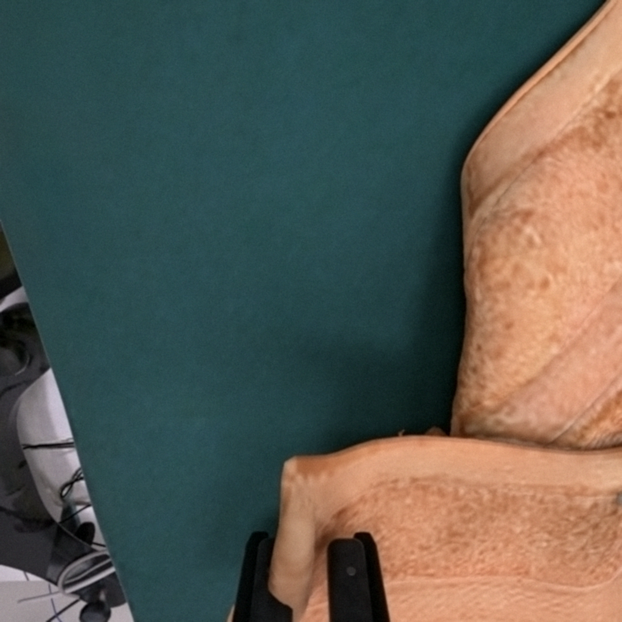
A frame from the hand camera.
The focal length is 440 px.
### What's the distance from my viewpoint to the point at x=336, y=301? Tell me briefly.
It's 16.6 cm away.

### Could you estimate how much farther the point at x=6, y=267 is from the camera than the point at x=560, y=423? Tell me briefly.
Approximately 51.3 cm.

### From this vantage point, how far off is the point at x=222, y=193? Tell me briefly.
14.9 cm.

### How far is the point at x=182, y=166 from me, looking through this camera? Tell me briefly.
I'd estimate 14.5 cm.

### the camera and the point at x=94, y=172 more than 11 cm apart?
yes

